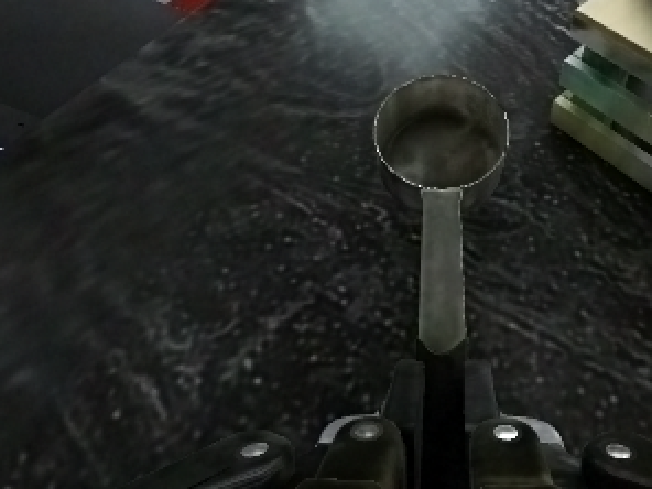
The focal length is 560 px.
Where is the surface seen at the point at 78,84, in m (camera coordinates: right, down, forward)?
(-0.199, -0.139, 0.516)

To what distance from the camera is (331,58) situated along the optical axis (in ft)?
0.834

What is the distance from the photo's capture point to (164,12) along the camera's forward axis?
54.8 cm

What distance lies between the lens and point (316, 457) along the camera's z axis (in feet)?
0.369

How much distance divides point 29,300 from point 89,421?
5.0 cm

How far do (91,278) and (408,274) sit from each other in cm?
10.8

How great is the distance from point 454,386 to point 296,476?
0.164ft

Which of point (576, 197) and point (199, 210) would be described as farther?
point (199, 210)

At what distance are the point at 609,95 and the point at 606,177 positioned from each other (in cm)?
3.6

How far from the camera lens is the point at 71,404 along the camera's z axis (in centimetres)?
20.1

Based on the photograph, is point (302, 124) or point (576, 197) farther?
point (302, 124)

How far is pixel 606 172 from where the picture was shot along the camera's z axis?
0.200 meters

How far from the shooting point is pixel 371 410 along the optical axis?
18.0 cm

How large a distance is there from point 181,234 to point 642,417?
6.55 inches

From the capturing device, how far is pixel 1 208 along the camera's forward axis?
243mm

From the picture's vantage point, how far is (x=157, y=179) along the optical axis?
237 mm

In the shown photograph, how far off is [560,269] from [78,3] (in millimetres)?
551

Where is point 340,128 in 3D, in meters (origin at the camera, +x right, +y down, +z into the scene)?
(0.007, -0.049, 0.234)

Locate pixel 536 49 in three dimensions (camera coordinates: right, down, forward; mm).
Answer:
(97, -90, 237)

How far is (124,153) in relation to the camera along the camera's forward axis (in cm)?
24.6
